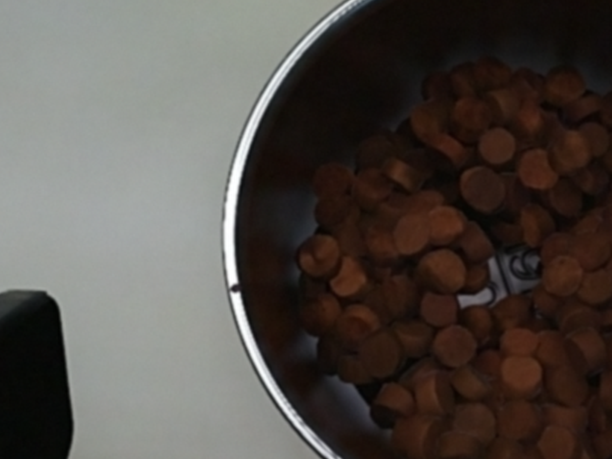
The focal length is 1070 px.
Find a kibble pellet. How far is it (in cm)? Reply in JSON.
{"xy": [485, 190], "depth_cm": 18.1}
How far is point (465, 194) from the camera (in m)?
0.181
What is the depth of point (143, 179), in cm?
23.1
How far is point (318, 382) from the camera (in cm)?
17.2
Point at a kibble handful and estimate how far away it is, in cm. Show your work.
Location: (393, 227)
Opposite edges: (307, 333), (436, 192)
Apparent size = √((436 - 307)² + (333 - 192)²) = 191 px
Actual size ≈ 3.2 cm
Depth = focal length × actual size / apparent size = 1070 × 3.2 / 191 = 17.9 cm
